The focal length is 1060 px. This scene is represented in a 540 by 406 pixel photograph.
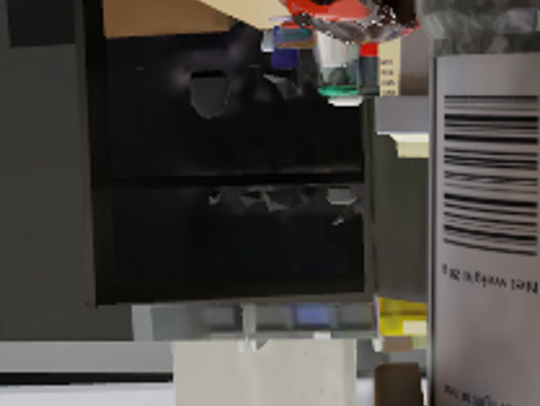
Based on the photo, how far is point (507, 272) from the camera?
12.7 cm

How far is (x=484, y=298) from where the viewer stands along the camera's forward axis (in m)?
0.130

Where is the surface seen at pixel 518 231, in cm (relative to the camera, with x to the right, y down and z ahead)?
(3.0, 0.3, 12.5)

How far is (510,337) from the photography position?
12.7 cm

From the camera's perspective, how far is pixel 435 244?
0.140 meters

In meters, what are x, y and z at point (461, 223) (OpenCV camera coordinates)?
(0.024, 0.003, 0.133)

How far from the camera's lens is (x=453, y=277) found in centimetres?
13.5

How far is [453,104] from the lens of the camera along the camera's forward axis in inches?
5.22

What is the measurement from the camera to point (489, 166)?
0.128 metres

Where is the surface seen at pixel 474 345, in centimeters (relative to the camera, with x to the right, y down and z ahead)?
(2.6, 1.8, 13.2)

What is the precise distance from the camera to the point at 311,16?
0.418 meters

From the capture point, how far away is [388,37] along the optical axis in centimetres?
40.0
